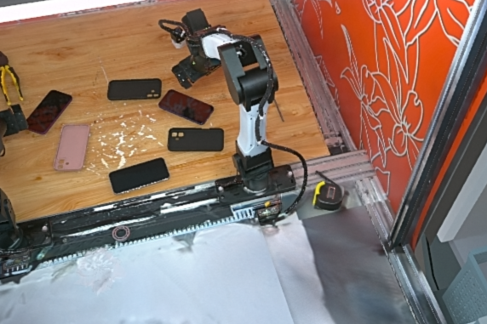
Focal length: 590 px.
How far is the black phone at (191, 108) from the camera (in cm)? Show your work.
Actual size ≈ 14.9 cm
Edges: (162, 97), (209, 116)
Size in the image = √((209 - 162)² + (116 - 97)²) = 51 px
Distance from the camera = focal length · actual size / size in the image = 590 · 14.9 / 51 = 172.4 cm
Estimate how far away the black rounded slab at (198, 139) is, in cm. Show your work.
Actual size ≈ 15.1 cm
Edges: (167, 139), (223, 139)
Size in the image = 223 - 167 = 56 px
Distance from the camera = focal length · actual size / size in the image = 590 · 15.1 / 56 = 159.1 cm
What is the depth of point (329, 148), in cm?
164.1
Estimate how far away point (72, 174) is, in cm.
151.7
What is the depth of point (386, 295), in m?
1.365
